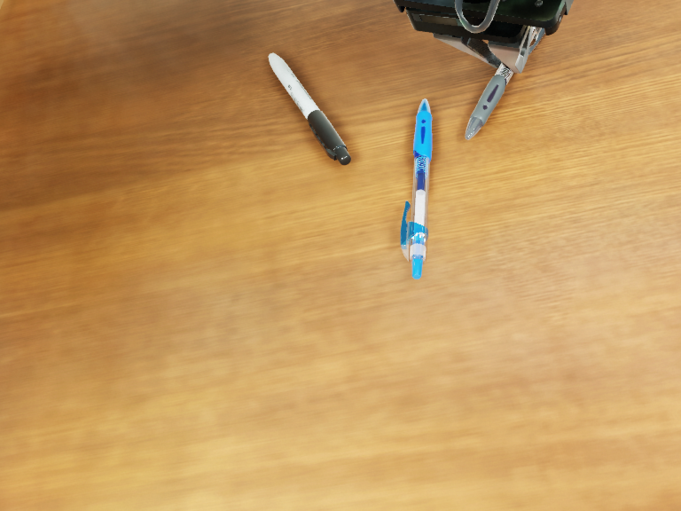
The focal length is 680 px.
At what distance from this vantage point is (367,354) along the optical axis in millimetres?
377

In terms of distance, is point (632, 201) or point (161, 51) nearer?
point (632, 201)

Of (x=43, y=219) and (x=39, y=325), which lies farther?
(x=43, y=219)

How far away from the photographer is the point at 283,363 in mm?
388

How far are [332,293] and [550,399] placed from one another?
0.140 metres

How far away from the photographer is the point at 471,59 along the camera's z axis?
0.489 metres

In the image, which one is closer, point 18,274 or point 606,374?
point 606,374

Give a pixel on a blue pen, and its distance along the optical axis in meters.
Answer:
(408, 240), 0.401 meters

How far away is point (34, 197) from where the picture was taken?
1.739 feet

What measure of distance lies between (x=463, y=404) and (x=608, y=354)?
79 mm

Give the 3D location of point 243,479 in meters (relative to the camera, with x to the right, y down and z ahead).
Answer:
(-0.050, 0.116, 0.356)

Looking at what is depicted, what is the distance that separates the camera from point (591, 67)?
0.453 m

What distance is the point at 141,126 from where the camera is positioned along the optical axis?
0.545m

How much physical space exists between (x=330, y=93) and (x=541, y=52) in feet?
0.510

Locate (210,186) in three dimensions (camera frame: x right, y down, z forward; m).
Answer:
(-0.091, -0.048, 0.486)

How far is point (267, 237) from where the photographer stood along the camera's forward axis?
44.5 cm

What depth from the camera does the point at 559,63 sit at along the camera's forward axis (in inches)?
18.24

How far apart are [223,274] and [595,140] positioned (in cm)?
24.9
